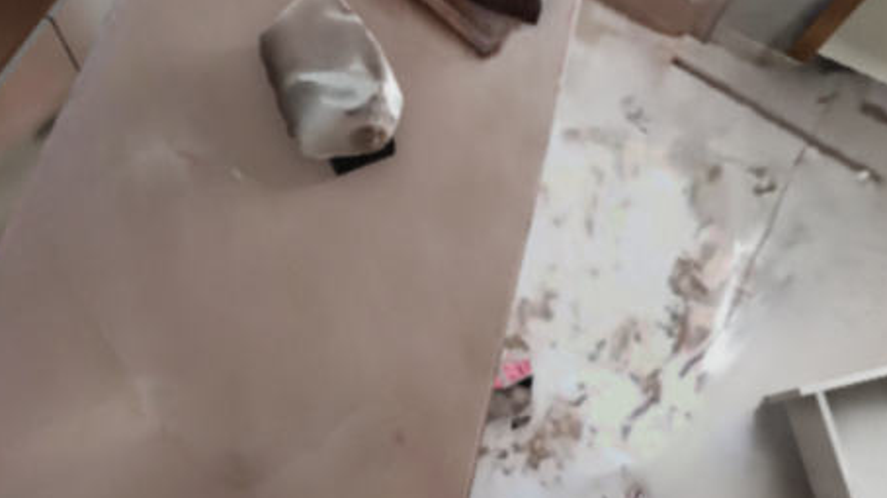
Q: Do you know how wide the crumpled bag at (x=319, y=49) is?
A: 10 centimeters.
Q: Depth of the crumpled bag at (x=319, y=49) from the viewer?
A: 69 centimeters.
